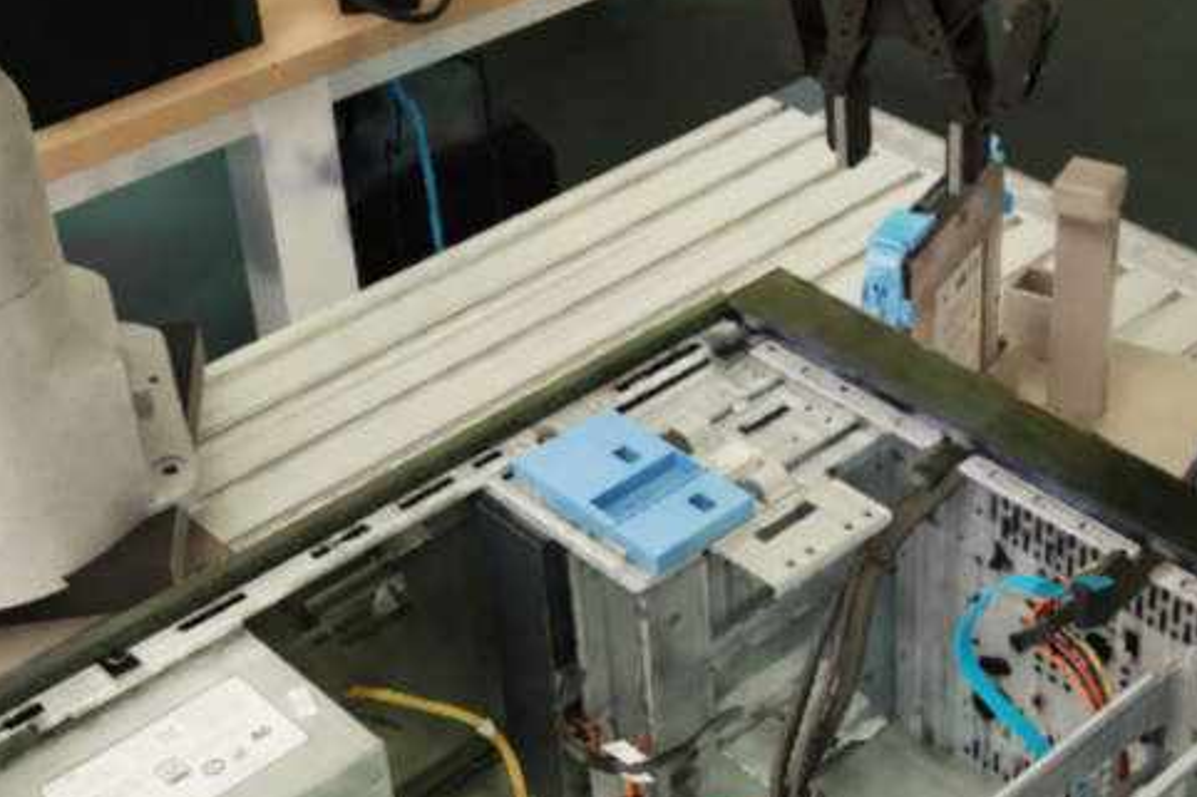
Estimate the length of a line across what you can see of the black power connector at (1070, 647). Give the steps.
True span ≈ 3.7 cm
Edges: (1032, 611), (1107, 682)
Span in the image = √((1107 - 1032)² + (682 - 611)²) = 103 px
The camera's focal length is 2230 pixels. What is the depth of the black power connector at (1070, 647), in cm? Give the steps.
Depth = focal length · true span / span in the image = 2230 · 3.7 / 103 = 80.1 cm
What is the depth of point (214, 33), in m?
1.60
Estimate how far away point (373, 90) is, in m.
2.17
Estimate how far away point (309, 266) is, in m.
1.72
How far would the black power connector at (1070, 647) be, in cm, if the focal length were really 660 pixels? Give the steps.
Depth = focal length · true span / span in the image = 660 · 3.7 / 103 = 23.7 cm
